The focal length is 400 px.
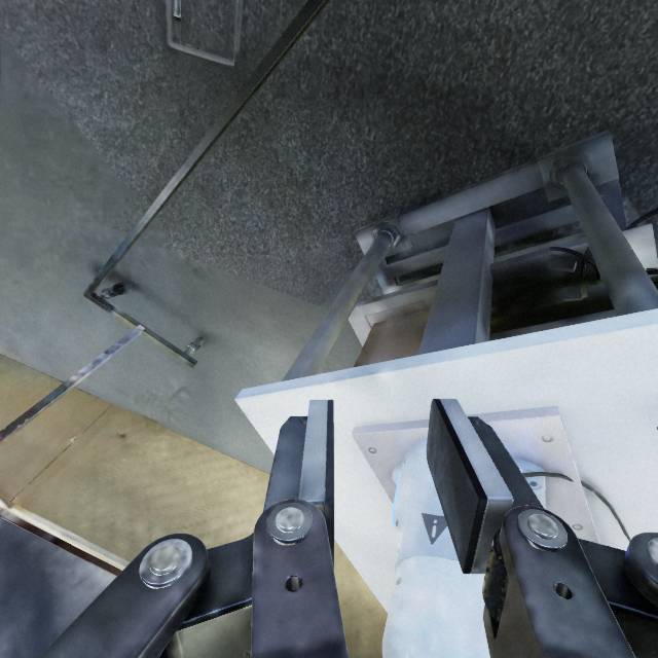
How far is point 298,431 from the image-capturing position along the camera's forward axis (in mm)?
100

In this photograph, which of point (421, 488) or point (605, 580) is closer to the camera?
point (605, 580)

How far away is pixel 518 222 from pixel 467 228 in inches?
6.00

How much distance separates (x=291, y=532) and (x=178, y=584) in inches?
0.69

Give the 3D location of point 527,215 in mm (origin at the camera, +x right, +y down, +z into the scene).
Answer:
(481, -275, 979)

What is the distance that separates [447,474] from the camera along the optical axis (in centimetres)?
9.5

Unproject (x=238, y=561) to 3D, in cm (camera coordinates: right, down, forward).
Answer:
(-1.5, 3.9, 6.8)

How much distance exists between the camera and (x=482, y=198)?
3.203ft

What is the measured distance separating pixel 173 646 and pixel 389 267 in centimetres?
114.0

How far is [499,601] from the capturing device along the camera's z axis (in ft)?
0.232

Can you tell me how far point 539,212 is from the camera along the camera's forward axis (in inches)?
38.08

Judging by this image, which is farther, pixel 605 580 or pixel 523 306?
pixel 523 306

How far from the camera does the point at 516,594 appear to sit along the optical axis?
0.060 m

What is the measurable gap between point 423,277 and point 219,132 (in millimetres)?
658

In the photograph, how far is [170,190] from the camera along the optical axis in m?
1.162

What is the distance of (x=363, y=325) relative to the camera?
38.08 inches

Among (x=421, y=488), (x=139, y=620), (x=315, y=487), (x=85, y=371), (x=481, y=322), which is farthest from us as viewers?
(x=85, y=371)
